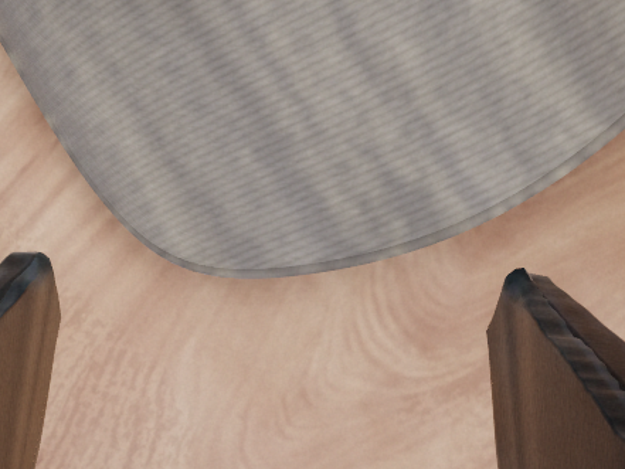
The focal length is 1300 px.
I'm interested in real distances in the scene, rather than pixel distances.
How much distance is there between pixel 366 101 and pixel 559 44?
0.04 meters

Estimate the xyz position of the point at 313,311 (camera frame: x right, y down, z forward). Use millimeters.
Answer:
(0, 18, 302)

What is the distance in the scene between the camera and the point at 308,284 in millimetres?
302

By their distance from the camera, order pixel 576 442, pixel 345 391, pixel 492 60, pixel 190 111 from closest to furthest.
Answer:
pixel 576 442 → pixel 492 60 → pixel 190 111 → pixel 345 391

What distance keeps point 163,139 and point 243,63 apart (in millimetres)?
29

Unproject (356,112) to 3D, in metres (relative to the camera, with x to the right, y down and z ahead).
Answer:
(0.009, -0.024, 0.254)

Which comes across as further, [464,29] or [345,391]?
[345,391]

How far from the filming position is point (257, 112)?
262 mm

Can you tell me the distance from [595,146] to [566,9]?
2.7cm

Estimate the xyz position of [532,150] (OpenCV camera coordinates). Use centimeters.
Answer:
(4.2, -1.6, 24.9)

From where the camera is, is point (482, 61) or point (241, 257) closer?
point (482, 61)

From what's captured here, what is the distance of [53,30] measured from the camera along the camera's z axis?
289 mm

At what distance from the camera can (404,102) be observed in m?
0.25

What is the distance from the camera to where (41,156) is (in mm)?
315

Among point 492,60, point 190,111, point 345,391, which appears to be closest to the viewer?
point 492,60

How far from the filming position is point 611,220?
0.28 m

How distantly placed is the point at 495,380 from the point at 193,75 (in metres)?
0.14

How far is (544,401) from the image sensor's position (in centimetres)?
12.4

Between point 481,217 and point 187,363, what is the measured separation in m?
0.09

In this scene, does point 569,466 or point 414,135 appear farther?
point 414,135

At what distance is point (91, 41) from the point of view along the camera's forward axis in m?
0.28

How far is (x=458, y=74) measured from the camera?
9.81 inches
